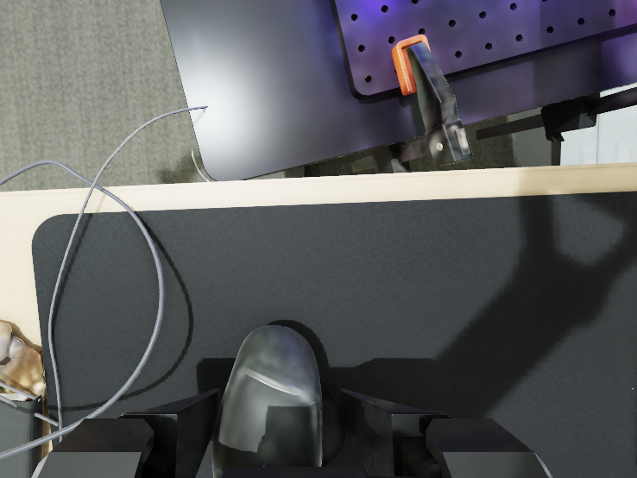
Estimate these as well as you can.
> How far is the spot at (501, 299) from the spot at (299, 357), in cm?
The distance is about 17.5 centimeters.
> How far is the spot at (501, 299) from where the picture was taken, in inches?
9.9 inches, roughly.
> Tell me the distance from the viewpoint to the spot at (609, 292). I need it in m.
I'd say 0.268 meters.
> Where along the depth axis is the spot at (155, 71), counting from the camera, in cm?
About 76.5 centimeters from the camera.
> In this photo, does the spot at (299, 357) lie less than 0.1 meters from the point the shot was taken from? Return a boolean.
False
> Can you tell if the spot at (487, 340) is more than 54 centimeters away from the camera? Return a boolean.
False
